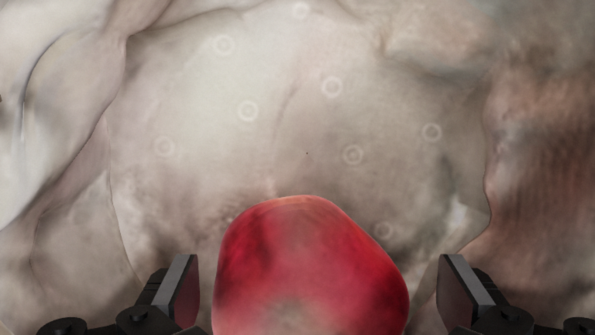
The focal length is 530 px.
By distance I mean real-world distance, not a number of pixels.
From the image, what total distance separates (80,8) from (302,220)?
3.82 inches

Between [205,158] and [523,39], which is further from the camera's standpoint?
[205,158]

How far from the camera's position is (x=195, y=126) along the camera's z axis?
226 mm

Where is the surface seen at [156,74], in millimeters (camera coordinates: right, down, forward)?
(-58, -38, 221)

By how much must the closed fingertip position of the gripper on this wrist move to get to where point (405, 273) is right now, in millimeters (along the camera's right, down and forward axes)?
(42, 10, 46)

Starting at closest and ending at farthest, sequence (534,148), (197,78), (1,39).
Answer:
(1,39), (534,148), (197,78)

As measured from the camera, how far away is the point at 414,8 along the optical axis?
19.5cm

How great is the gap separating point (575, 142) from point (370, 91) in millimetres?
85

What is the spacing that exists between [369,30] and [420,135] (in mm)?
51

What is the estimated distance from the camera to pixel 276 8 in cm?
21.3

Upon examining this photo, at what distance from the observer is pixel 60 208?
0.17 meters

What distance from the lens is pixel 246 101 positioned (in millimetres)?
225

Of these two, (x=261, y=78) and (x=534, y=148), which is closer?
(x=534, y=148)

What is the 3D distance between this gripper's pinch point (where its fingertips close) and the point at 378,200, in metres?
0.05

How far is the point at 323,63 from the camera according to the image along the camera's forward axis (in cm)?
22.3

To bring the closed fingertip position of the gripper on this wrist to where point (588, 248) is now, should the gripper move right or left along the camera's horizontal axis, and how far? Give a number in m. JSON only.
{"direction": "right", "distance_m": 0.081}

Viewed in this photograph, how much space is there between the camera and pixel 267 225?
18.4 centimetres

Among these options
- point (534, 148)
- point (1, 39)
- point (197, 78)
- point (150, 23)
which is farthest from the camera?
point (197, 78)

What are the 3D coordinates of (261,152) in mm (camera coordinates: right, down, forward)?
(-15, -6, 230)

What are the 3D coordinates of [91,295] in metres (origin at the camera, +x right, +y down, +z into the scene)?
(-0.069, 0.043, 0.178)

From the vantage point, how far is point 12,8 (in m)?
0.13

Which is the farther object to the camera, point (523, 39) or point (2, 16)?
point (523, 39)

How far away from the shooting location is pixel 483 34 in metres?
0.19

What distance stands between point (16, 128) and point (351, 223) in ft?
0.38

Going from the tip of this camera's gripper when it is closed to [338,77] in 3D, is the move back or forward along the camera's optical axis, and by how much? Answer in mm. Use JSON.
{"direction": "forward", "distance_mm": 27}

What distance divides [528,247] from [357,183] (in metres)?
0.08

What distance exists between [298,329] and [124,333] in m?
0.06
